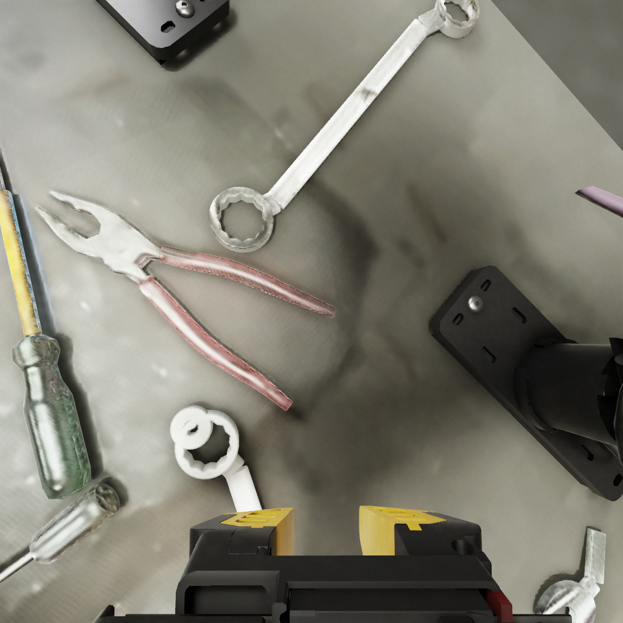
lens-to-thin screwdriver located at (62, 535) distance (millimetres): 185
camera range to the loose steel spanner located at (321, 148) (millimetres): 248
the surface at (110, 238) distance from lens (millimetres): 213
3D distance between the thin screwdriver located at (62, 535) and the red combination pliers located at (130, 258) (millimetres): 164
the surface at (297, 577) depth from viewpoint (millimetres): 72
